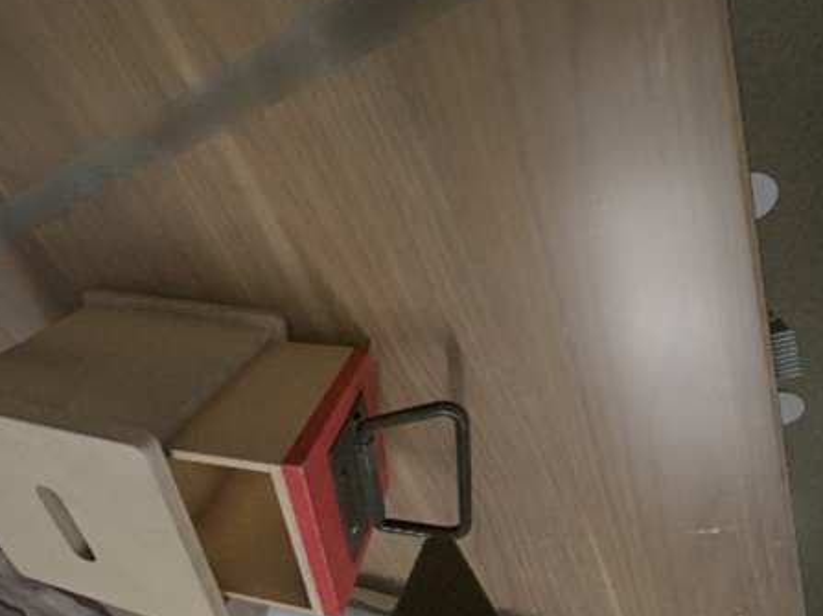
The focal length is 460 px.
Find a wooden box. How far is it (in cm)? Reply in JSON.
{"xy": [69, 471], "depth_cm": 20.9}
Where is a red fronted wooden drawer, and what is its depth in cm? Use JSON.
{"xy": [310, 412], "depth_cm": 21.9}
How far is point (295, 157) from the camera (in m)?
0.229
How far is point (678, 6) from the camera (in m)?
0.163
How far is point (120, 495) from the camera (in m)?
0.207
